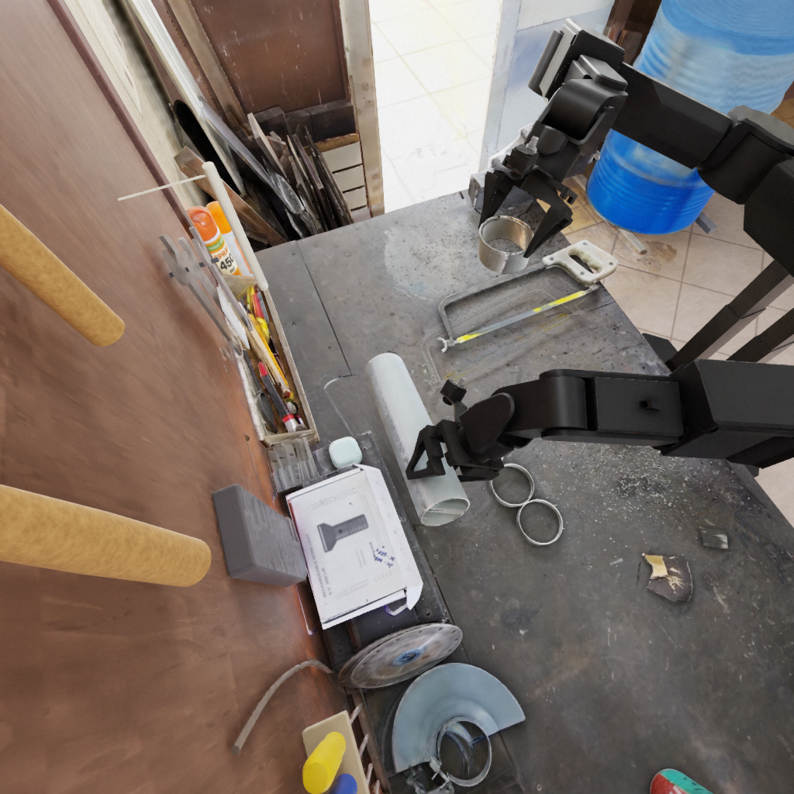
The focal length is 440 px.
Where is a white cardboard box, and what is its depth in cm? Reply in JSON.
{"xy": [352, 561], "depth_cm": 58.1}
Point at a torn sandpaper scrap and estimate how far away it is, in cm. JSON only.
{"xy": [663, 578], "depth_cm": 71.5}
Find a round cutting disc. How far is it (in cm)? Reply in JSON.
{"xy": [370, 669], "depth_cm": 59.4}
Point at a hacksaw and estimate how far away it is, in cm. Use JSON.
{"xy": [586, 247], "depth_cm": 99.7}
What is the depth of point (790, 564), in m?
0.723
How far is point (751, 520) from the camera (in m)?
0.754
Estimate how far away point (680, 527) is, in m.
0.753
